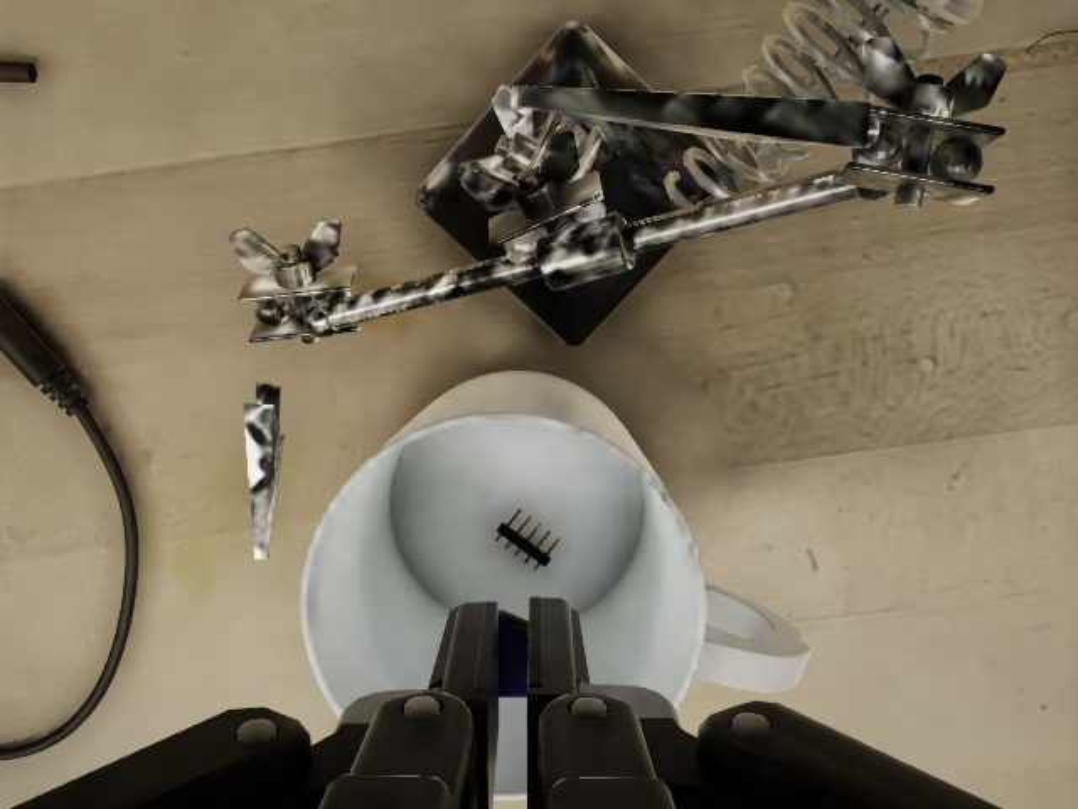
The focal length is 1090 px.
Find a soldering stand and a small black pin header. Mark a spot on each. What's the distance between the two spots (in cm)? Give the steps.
Soldering stand: pixel (533, 189), depth: about 19.0 cm
Small black pin header: pixel (533, 548), depth: about 26.3 cm
Gap across the image: about 7.2 cm
Depth gap = 26.3 - 19.0 = 7.3 cm
Total distance = sqrt(gap across the image^2 + depth gap^2) = sqrt(7.2^2 + 7.3^2) = 10.3 cm
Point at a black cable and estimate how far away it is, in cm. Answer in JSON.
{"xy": [32, 363], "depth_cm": 26.4}
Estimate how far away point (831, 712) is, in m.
0.288
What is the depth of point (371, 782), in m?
0.106
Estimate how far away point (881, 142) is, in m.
0.163
